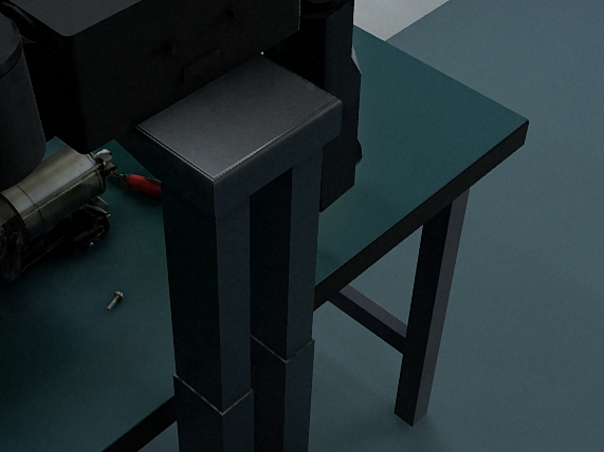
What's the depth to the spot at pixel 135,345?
134 cm

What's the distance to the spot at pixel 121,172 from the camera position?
156 cm

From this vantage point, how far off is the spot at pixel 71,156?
137 cm

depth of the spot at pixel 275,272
108 cm

